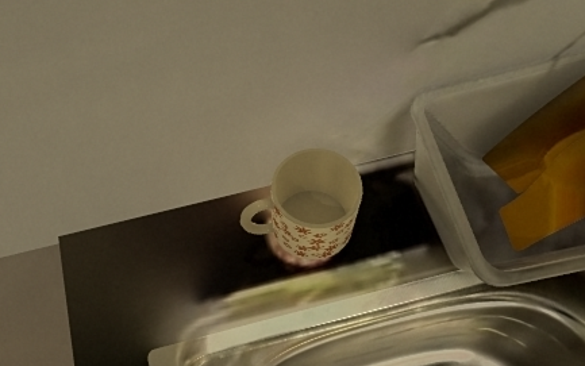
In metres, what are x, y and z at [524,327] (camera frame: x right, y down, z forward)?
(0.225, 0.145, 0.623)

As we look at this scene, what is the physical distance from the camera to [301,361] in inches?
23.12

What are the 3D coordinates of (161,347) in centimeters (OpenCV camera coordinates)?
(-12.3, 15.5, 53.8)

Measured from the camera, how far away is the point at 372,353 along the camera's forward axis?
0.644 m

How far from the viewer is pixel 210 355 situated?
53.9cm

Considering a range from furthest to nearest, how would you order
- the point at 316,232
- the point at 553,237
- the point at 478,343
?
the point at 478,343 > the point at 553,237 > the point at 316,232

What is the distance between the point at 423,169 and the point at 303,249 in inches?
5.17

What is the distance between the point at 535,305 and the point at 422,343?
0.128 meters

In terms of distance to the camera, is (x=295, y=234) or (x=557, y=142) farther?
(x=557, y=142)

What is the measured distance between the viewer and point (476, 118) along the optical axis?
590mm

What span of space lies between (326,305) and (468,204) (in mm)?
173

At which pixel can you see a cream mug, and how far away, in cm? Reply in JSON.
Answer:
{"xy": [314, 183], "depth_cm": 60.2}

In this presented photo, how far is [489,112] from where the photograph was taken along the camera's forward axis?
0.590m

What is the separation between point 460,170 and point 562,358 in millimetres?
208

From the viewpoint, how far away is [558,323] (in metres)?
0.592

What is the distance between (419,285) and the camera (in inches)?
22.68

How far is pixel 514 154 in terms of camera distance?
1.997ft

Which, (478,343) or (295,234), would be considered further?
(478,343)
